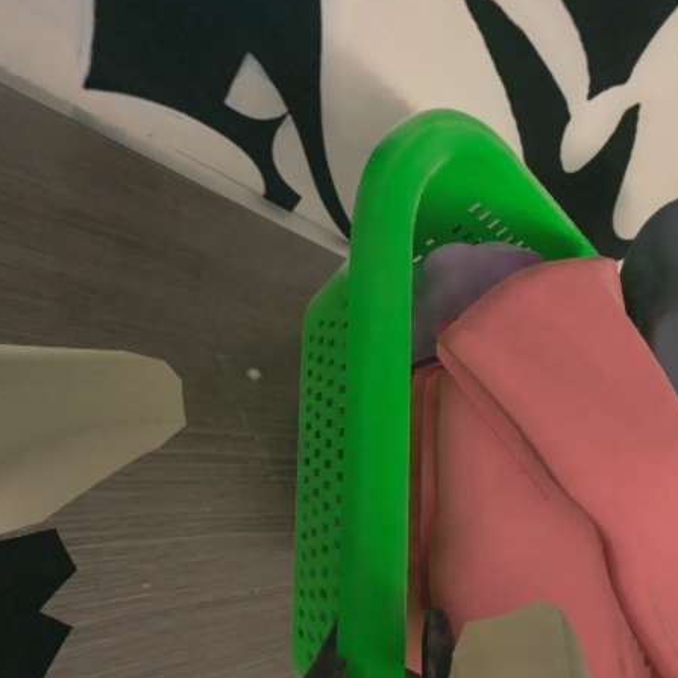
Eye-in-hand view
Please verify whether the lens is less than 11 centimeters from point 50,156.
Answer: No.
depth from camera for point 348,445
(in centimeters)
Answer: Approximately 8.9 centimeters.
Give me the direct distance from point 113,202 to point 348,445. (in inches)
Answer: Approximately 8.5 inches.
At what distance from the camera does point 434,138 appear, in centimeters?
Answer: Approximately 11.9 centimeters.
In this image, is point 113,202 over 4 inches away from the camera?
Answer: Yes.
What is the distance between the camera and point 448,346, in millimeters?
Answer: Approximately 96 millimeters.
